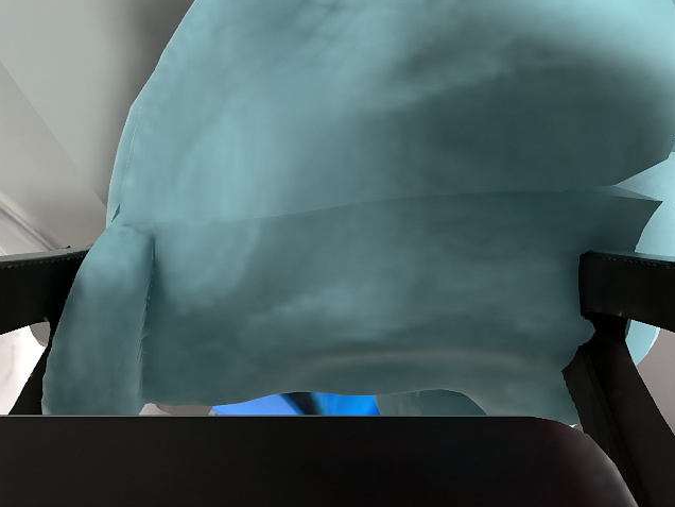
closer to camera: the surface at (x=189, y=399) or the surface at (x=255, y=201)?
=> The surface at (x=255, y=201).
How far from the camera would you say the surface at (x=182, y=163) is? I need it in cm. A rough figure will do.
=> About 8 centimeters.
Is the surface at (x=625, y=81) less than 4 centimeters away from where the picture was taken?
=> No.
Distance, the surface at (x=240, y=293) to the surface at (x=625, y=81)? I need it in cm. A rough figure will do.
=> About 5 centimeters.
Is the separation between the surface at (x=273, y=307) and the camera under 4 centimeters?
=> No.
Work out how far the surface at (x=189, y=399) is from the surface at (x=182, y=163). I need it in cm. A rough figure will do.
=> About 4 centimeters.
